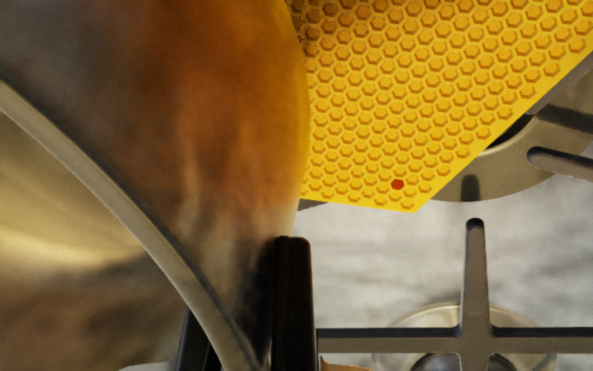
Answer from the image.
<question>Need depth of the point at (363, 9) from the camera.</question>
<answer>19.4 cm</answer>
<question>Need depth of the point at (516, 155) from the camera.</question>
<answer>26.7 cm</answer>
<question>Need depth of the point at (55, 345) from the camera.</question>
<answer>20.1 cm</answer>
<question>Need depth of the point at (221, 16) from the camera.</question>
<answer>10.7 cm</answer>
<question>Need depth of the point at (49, 339) from the camera.</question>
<answer>20.3 cm</answer>
<question>Need depth of the point at (386, 306) from the camera.</question>
<answer>39.9 cm</answer>
